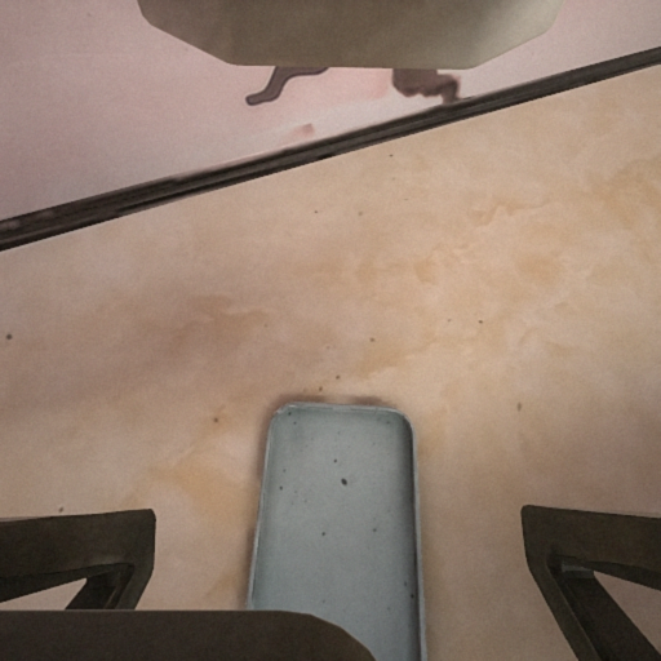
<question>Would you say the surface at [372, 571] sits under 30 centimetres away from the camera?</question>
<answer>Yes.</answer>
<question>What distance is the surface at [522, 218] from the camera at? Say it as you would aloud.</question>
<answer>Twenty-five centimetres.</answer>
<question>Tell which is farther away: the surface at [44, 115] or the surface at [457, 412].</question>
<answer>The surface at [44, 115].</answer>
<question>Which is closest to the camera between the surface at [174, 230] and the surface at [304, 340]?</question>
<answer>The surface at [304, 340].</answer>
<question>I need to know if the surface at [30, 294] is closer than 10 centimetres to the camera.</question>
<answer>No.</answer>
